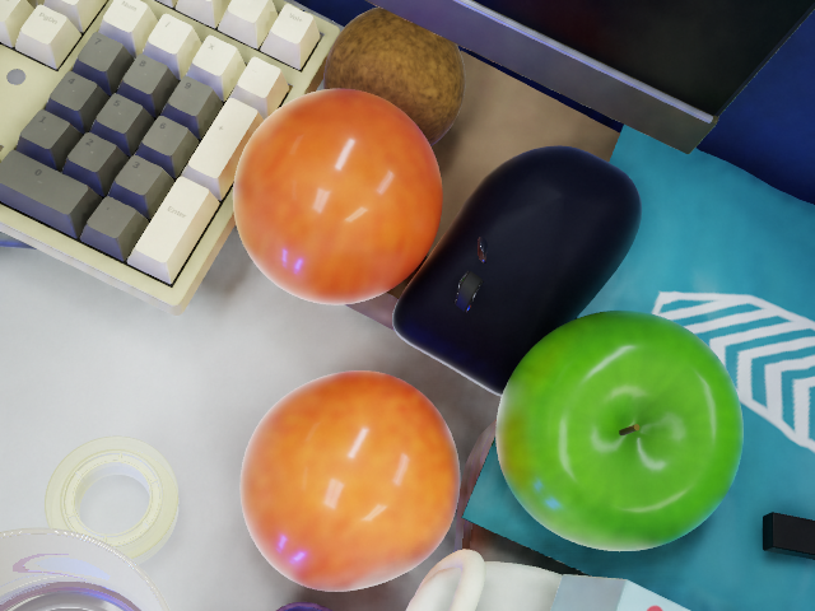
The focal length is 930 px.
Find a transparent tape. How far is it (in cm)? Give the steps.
Location: (139, 541)
Edges: (56, 467), (176, 517)
Size in pixels = √((176 - 56)² + (517 - 467)²) = 130 px
Actual size ≈ 4.6 cm
Depth = focal length · actual size / size in pixels = 930 · 4.6 / 130 = 32.9 cm
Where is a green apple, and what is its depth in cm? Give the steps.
Location: (600, 388)
Edges: (495, 430), (743, 430)
Size in pixels = 743 - 495 = 248 px
Actual size ≈ 7.8 cm
Depth = focal length · actual size / size in pixels = 930 · 7.8 / 248 = 29.2 cm
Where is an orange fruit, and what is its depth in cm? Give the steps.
Location: (339, 486)
Edges: (242, 507), (457, 453)
Size in pixels = √((457 - 242)² + (507 - 453)²) = 222 px
Actual size ≈ 7.3 cm
Depth = focal length · actual size / size in pixels = 930 · 7.3 / 222 = 30.6 cm
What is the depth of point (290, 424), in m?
0.301
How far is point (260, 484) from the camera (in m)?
0.301
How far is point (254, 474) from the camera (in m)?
0.304
